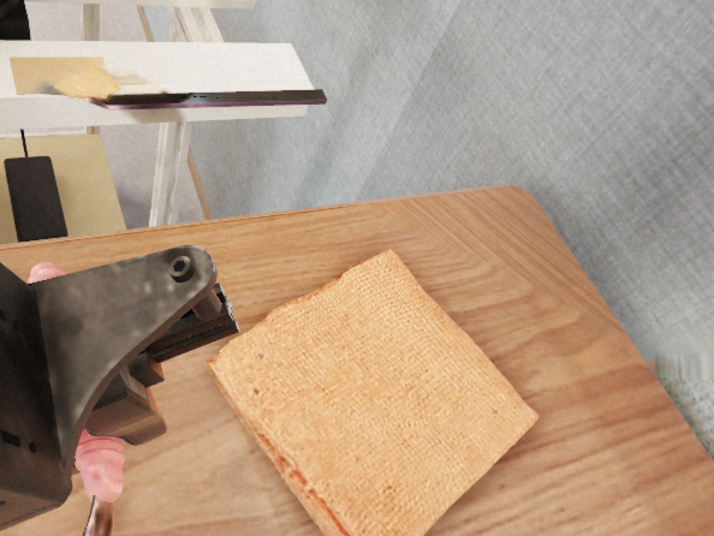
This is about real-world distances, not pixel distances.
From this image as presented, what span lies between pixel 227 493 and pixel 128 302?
116mm

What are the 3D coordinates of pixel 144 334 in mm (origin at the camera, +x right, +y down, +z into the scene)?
(-42, 13, 113)

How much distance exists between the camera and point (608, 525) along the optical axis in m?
0.255

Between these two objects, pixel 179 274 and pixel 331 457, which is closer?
pixel 179 274

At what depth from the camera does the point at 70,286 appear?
11.9 cm

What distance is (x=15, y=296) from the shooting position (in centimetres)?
10.8

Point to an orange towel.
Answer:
(345, 391)

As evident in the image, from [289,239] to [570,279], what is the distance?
16.0 cm

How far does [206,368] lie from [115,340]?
0.395 feet

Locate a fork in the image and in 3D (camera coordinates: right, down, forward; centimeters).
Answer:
[96,471], at (-6.8, 5.3, 14.5)

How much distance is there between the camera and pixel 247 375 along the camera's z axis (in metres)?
0.226

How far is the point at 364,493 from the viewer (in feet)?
0.711

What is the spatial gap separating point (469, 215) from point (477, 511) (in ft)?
0.530

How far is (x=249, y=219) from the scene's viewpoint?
28.0 cm

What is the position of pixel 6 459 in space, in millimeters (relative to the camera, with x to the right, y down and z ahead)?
(-54, 29, 84)

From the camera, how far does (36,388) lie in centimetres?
10.3

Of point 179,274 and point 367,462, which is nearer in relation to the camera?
point 179,274

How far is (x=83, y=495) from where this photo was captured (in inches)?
7.40

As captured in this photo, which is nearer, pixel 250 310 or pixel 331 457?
pixel 331 457
